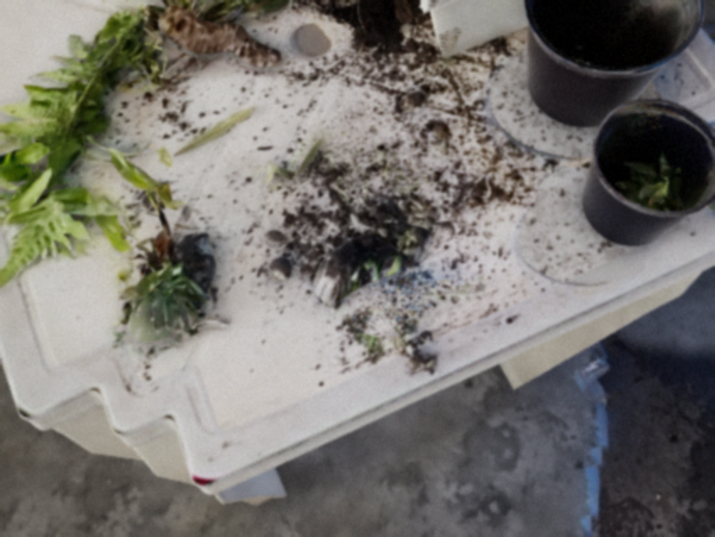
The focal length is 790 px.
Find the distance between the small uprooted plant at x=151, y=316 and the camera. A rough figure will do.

about 60 cm

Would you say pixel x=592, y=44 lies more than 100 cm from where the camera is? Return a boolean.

false

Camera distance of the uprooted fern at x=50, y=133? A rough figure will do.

about 68 cm

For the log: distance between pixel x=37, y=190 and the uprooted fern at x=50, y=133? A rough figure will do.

about 5 cm

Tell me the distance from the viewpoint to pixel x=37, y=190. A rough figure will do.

about 67 cm

